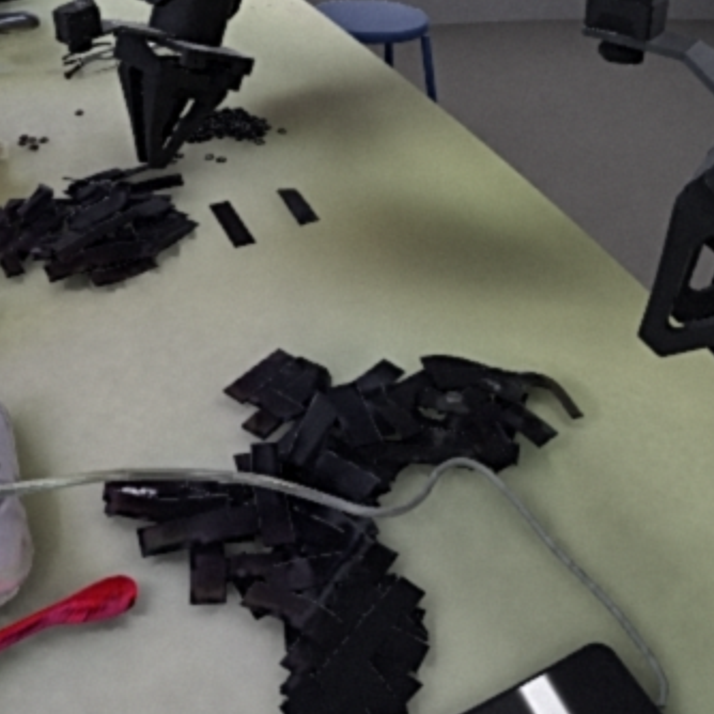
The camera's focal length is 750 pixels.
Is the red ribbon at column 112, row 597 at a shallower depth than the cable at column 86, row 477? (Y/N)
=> N
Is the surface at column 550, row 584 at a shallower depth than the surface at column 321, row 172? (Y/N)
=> Y
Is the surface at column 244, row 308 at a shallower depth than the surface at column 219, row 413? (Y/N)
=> N
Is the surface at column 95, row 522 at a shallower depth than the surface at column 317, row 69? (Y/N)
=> Y
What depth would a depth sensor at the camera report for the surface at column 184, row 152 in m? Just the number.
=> 0.577
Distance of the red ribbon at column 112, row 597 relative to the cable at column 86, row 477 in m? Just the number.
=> 0.088
